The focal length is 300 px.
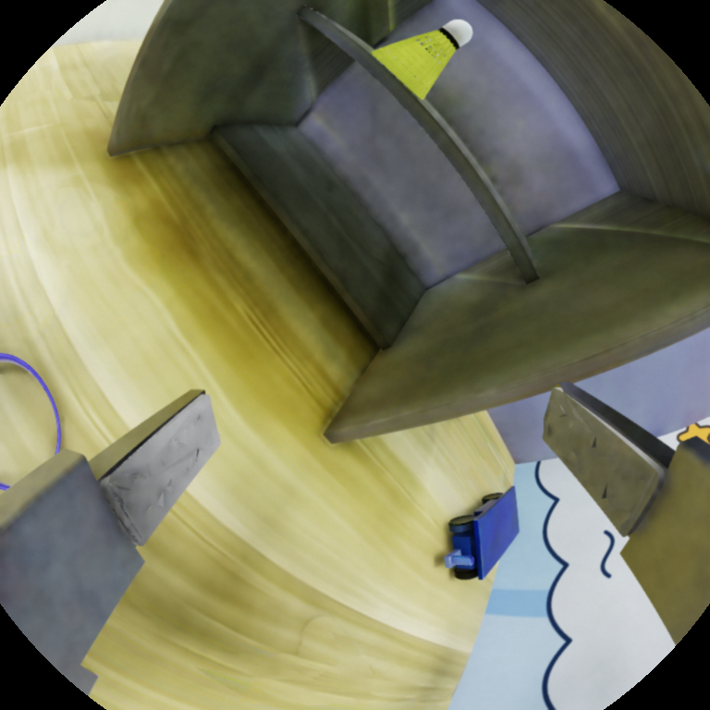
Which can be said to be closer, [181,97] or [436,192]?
[181,97]

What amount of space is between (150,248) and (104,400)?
4.37 inches

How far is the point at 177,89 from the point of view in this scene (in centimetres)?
14.0

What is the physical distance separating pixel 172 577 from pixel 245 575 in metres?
0.047

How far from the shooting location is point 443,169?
0.978ft

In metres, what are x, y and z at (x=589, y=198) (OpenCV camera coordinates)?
(0.268, -0.179, 0.234)

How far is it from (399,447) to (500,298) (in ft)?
0.552

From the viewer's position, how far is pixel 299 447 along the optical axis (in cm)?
20.7

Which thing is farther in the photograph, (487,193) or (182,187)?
(182,187)

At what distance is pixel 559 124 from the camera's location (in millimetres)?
203

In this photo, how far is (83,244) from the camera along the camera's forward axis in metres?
0.131

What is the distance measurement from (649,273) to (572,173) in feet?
0.733

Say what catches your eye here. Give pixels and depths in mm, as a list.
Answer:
- blue toy cart (474,551): 261 mm
- dark blue wristband (26,367): 84 mm
- gray rack (452,364): 182 mm

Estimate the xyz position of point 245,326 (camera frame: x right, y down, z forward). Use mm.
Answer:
(-81, -21, 209)

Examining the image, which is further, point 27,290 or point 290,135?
point 290,135

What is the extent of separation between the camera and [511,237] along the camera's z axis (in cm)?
18.4

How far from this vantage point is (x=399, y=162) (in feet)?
1.031

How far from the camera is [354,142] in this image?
1.050 feet
